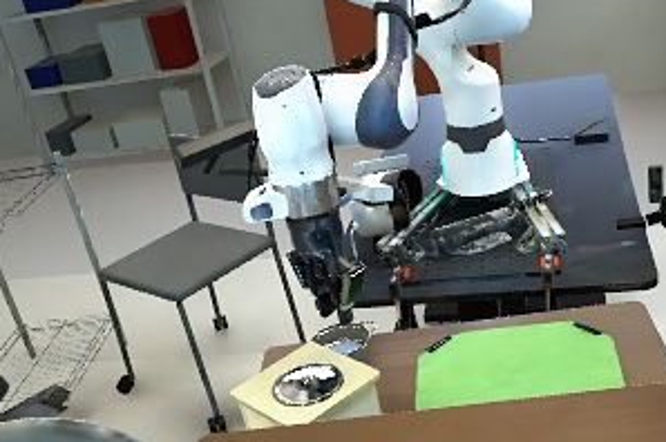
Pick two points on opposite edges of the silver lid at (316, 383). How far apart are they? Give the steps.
True size ≈ 9.6 cm
Opposite edges: (275, 383), (343, 383)
Size in pixels = 343 − 275 = 68 px
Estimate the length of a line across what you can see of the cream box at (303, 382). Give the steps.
True size ≈ 20.4 cm
Opposite edges: (230, 391), (379, 374)
Size in pixels = √((379 − 230)² + (391 − 374)²) = 150 px
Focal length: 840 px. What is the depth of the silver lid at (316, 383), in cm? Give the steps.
Distance = focal length × true size ÷ size in pixels = 840 × 9.6 ÷ 68 = 118.6 cm
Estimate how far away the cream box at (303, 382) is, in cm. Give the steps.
Distance = focal length × true size ÷ size in pixels = 840 × 20.4 ÷ 150 = 114.2 cm
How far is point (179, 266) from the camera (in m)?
2.470
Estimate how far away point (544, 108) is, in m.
2.236
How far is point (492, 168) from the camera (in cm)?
163.2
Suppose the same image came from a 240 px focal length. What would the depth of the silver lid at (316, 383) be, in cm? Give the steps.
Distance = focal length × true size ÷ size in pixels = 240 × 9.6 ÷ 68 = 33.9 cm
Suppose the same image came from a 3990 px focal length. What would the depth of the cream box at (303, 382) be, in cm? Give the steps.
Distance = focal length × true size ÷ size in pixels = 3990 × 20.4 ÷ 150 = 542.6 cm
